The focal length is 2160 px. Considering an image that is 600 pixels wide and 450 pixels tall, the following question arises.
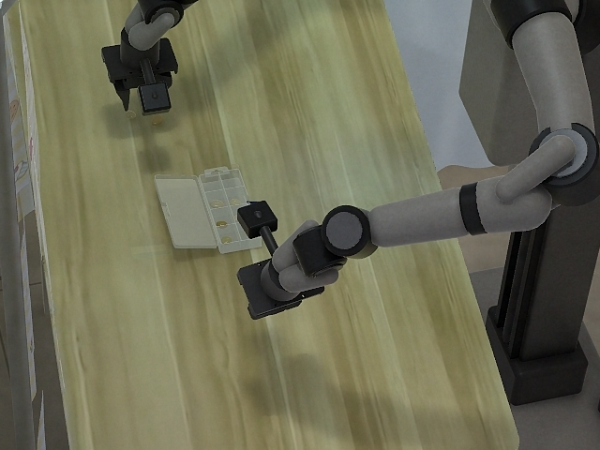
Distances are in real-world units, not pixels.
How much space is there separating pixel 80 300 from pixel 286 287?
0.41 m

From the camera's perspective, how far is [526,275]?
11.194 feet

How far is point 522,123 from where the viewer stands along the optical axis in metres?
3.05

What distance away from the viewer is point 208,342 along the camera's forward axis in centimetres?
299.8

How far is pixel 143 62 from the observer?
122.48 inches

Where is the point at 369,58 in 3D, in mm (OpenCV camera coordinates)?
(109, -261, 3382)

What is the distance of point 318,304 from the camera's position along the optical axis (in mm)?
3053

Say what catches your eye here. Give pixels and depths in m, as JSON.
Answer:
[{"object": "clear plastic compartment box", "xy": [190, 214], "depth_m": 3.125}]

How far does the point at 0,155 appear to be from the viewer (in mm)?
2109

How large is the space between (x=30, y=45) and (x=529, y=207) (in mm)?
1075

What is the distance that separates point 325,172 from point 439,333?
0.34 metres

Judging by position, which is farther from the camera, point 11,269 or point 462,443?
point 462,443

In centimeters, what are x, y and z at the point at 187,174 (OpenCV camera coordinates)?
(-16.6, -7.4, 320.2)

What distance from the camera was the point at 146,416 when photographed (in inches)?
114.57

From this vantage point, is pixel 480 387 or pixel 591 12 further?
pixel 480 387

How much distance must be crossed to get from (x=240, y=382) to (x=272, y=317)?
0.12 meters

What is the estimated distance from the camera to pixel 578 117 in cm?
260.8

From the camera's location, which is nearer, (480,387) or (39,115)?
(480,387)
